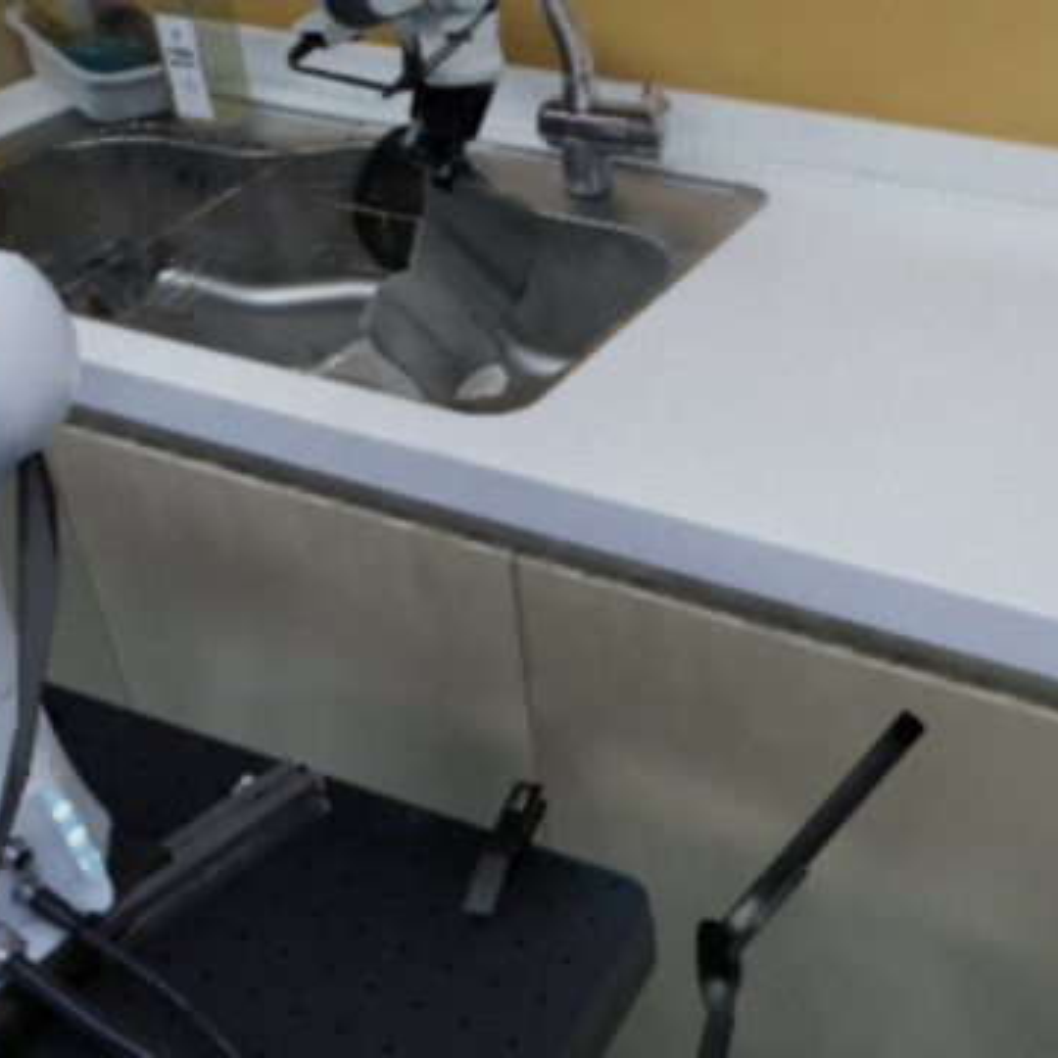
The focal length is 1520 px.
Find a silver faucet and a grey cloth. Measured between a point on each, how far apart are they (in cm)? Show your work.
Silver faucet: at (577, 130), depth ≈ 147.2 cm
Grey cloth: at (415, 307), depth ≈ 137.5 cm
Gap in the image plane ≈ 23.1 cm
Depth gap = 147.2 - 137.5 = 9.7 cm
Distance = sqrt(gap in the image plane^2 + depth gap^2) = sqrt(23.1^2 + 9.7^2) = 25.1 cm
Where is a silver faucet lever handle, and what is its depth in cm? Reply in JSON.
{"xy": [650, 116], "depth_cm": 140.1}
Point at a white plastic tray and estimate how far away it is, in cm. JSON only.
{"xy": [121, 98], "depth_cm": 168.5}
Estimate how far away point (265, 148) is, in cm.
165.9
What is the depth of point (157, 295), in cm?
175.7
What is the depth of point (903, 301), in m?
1.290
